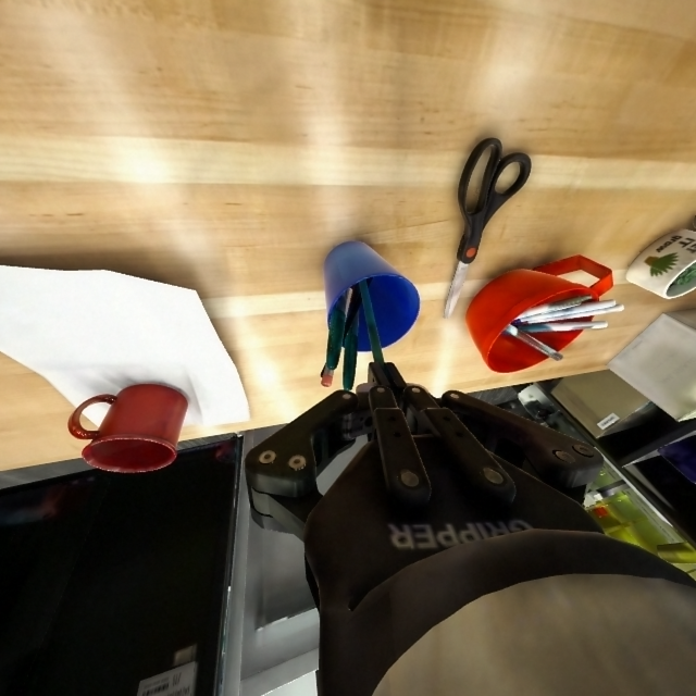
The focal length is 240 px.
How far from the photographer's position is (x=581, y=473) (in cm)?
8.0

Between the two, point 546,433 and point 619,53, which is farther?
point 619,53

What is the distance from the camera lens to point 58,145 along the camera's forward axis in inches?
6.47

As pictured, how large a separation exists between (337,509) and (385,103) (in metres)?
0.264

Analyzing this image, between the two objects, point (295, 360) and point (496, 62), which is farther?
point (295, 360)

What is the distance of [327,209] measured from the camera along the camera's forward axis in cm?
22.7

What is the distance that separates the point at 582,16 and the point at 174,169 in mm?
323

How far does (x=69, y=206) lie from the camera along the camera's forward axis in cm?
18.6

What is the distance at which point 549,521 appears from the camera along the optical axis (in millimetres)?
65

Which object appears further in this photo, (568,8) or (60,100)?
(568,8)

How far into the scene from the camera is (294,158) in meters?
0.196

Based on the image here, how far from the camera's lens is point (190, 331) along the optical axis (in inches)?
9.82

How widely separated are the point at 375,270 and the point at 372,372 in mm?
81

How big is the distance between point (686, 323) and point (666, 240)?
26.0 centimetres

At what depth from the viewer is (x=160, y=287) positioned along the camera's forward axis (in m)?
0.199

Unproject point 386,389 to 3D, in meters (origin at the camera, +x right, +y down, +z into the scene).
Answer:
(0.020, 0.021, 0.123)

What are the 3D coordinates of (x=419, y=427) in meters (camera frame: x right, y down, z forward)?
(0.032, 0.036, 0.107)
